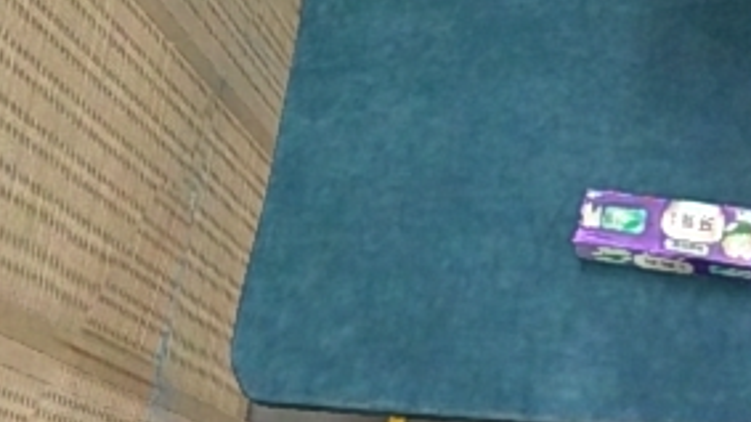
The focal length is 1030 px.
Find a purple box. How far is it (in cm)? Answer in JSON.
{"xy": [622, 218], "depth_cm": 94.4}
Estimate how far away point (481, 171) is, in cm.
104.2
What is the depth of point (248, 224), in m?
1.764
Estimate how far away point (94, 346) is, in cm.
132.1
